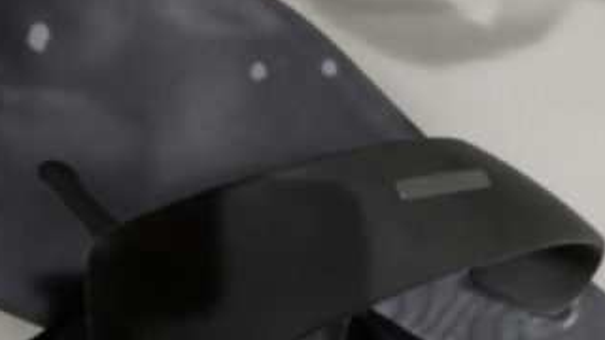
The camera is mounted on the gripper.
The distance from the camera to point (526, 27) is 14.5cm.
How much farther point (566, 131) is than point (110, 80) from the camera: 7.0cm.
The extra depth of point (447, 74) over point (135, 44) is 5.2cm.
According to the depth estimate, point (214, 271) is 6.0cm from the camera.
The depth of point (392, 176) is 7.4cm.
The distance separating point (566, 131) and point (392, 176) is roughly 10.9cm.
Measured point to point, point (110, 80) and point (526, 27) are 13.4cm apart.
